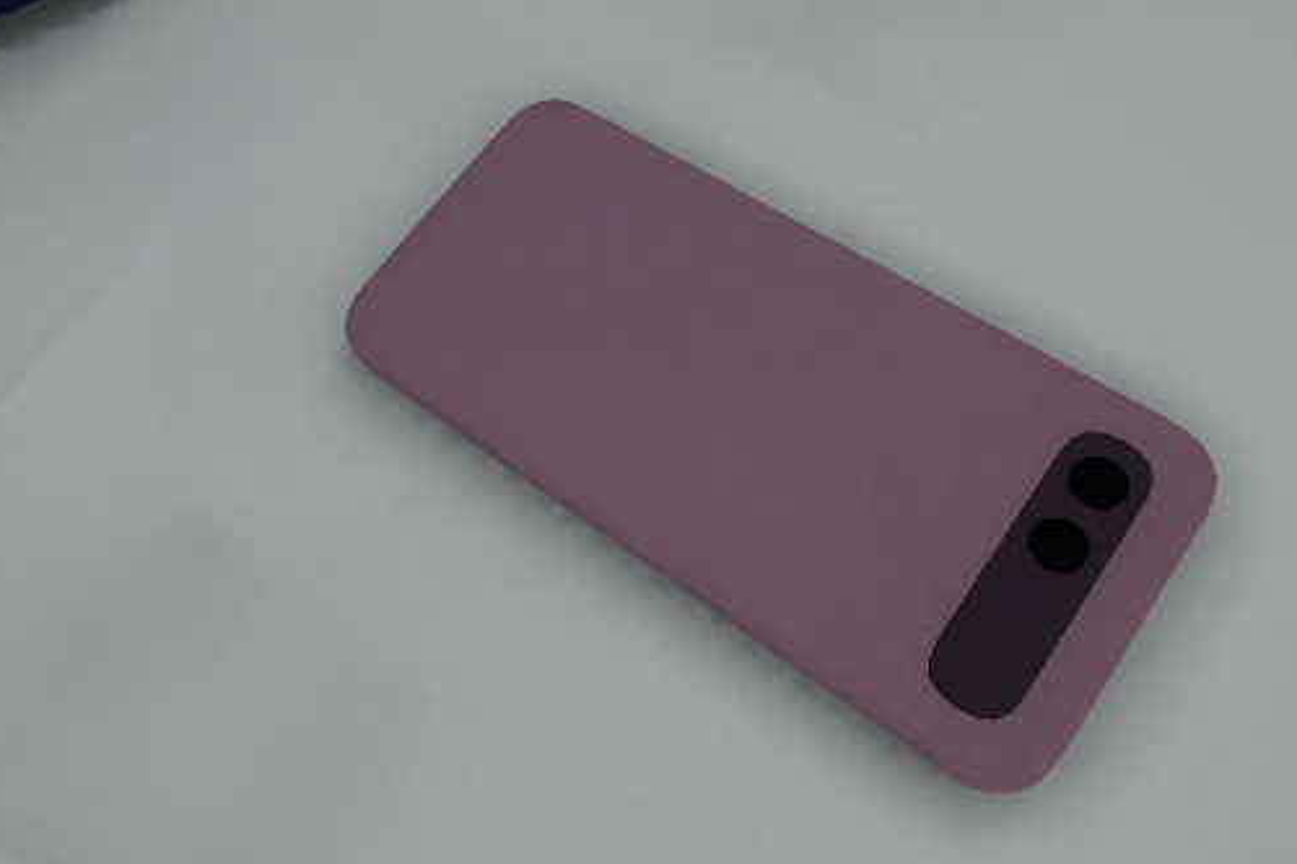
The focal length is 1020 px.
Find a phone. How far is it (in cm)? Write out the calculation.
Pixel: (584, 260)
Opposite edges: (446, 191), (1130, 647)
Size in the image = sqrt((1130 - 446)^2 + (647 - 191)^2) = 822 px
Real size ≈ 15.8 cm
Depth = focal length * real size / size in the image = 1020 * 15.8 / 822 = 19.6 cm
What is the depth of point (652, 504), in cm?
19.1
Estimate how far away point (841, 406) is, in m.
0.193
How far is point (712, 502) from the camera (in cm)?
19.0
